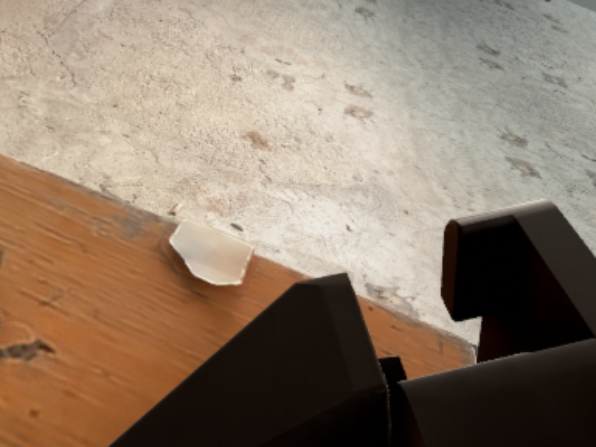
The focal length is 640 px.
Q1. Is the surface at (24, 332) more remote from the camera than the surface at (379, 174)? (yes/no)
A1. no

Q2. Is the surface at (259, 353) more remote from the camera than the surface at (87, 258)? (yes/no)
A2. no

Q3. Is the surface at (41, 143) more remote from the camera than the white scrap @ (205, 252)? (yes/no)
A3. yes

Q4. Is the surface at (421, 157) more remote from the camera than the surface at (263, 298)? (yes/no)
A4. yes

